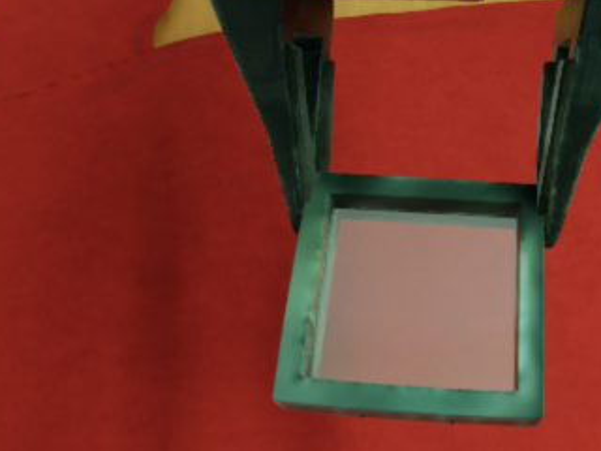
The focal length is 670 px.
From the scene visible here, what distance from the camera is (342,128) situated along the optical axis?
37.8cm

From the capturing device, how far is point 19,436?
0.322 m

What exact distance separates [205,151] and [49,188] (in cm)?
10.3

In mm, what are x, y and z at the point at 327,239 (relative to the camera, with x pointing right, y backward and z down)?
(8, -195, 4)

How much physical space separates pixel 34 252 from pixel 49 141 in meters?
0.079

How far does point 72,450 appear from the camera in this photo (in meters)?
0.314

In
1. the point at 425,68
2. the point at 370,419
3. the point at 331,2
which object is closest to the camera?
the point at 331,2

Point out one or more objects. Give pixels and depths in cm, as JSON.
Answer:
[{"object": "dark green box", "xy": [417, 252], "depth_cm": 18.9}]

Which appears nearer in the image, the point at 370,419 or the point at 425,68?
the point at 370,419

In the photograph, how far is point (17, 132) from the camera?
1.395 feet

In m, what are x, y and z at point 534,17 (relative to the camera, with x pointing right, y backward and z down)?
(0.147, -0.399, -0.136)

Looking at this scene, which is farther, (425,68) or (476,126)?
(425,68)

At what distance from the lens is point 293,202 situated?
19.3 cm

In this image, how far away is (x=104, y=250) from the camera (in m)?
0.366

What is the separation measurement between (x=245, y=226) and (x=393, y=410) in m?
0.209

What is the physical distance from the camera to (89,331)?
34.4cm

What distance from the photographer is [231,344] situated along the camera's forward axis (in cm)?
32.6

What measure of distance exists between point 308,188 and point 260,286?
0.155 m
